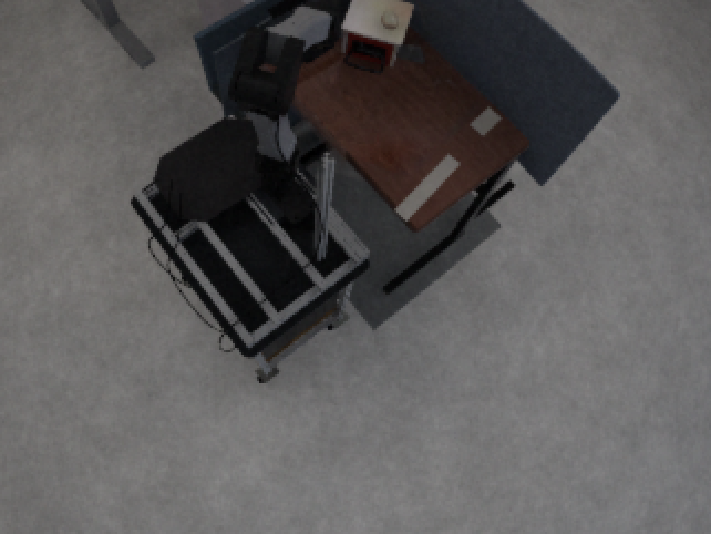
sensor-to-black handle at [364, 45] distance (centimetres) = 124
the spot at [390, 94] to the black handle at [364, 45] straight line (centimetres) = 13
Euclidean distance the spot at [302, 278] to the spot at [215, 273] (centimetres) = 19
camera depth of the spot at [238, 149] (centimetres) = 118
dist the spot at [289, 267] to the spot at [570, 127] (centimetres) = 70
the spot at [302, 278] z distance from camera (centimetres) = 116
